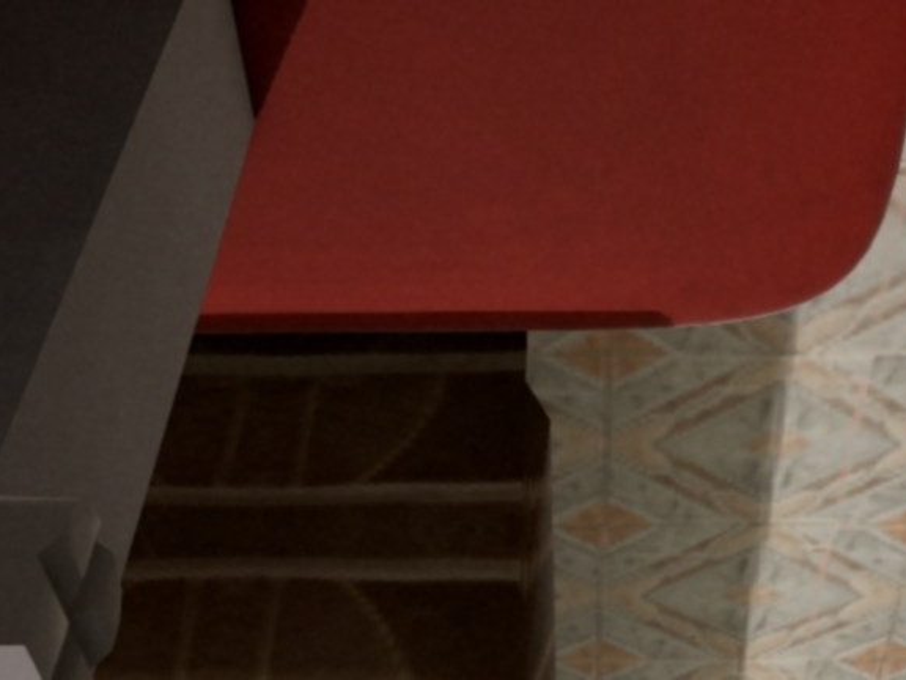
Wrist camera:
Tell me the distance from the camera to the spot at <10, 447>. Answer in inches. A rough figure will do. Tell me briefly.
Answer: Estimated at 20 inches.
How much left-right adjustment before the fingers are lined up with the spot at <10, 447>, in inches? A rough figure will do. Reply in plain English.
Answer: 8 inches to the left to line up with the spot at <10, 447>.
